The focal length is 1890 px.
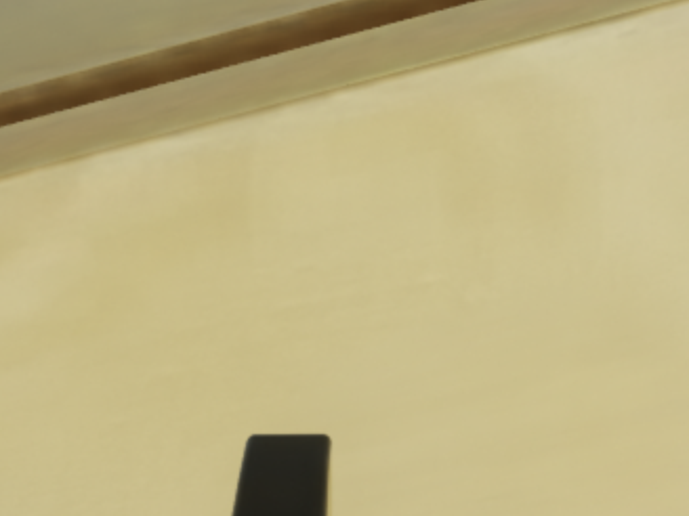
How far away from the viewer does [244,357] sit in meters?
0.244

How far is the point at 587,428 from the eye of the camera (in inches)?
9.82

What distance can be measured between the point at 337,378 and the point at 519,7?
0.053 meters

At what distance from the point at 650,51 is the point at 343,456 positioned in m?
0.067

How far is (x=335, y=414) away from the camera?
0.248 metres

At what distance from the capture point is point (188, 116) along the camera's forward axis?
0.236m

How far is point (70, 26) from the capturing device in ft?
0.989

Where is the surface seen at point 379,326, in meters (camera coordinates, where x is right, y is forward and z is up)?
(0.004, 0.243, -0.009)

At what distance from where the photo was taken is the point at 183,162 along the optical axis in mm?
233

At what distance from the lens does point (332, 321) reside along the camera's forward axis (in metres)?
0.242

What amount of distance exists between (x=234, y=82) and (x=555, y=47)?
42mm

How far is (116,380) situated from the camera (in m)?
0.245

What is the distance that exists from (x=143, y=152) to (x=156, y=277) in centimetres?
1.7

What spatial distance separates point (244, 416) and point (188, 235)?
2.7 cm

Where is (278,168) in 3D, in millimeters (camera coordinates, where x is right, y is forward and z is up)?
(-8, 234, 11)

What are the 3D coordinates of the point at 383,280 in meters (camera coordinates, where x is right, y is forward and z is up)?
(0.005, 0.240, -0.003)

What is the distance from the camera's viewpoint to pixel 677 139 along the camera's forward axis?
23.4cm
